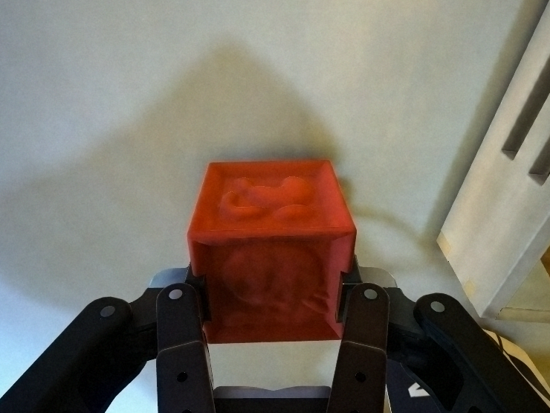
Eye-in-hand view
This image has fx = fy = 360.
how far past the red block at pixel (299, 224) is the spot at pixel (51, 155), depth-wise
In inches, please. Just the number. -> 2.2
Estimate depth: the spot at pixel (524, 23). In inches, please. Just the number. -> 5.5
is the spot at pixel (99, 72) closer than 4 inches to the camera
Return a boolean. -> false
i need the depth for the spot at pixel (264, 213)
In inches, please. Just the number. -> 5.0
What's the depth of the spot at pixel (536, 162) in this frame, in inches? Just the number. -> 5.3
